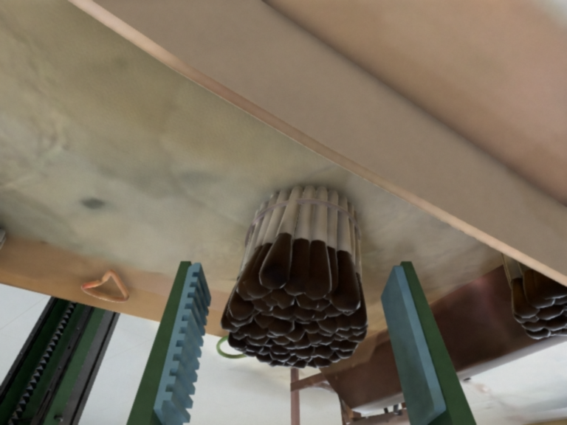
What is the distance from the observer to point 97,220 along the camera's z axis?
152mm

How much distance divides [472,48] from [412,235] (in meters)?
0.101

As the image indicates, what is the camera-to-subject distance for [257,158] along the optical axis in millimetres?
127

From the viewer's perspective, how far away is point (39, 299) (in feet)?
5.361

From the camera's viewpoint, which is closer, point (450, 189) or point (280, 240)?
point (450, 189)

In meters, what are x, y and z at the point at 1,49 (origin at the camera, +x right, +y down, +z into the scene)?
(-0.085, -0.049, 0.099)

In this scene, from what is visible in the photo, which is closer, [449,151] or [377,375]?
[449,151]

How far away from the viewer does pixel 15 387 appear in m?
0.660

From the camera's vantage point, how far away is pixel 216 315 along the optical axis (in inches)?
8.55

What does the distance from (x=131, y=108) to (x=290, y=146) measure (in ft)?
0.187

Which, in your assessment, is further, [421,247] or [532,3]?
[421,247]

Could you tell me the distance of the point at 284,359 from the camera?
0.405 feet

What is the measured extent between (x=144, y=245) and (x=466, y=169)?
0.146m

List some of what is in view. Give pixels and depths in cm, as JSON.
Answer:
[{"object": "pale orange rubber band", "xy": [86, 288], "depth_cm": 18.7}]

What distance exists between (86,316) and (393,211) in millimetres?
781

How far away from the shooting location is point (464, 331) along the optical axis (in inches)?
7.18

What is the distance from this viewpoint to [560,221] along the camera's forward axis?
0.089m

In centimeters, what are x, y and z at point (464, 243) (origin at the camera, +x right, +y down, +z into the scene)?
(9.1, 1.5, 16.4)
